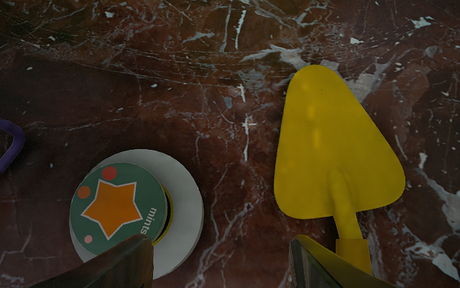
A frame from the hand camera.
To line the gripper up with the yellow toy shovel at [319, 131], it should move 0.057 m to the right and 0.001 m up.
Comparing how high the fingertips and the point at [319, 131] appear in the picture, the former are lower.
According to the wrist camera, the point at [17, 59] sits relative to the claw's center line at 0.040 m up.
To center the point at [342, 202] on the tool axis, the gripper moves 0.065 m to the right and 0.031 m down.
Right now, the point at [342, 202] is 0.118 m from the gripper tips.
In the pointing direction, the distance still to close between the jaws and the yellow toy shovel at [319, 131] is 0.122 m.
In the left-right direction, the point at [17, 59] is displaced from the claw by 0.140 m to the left.
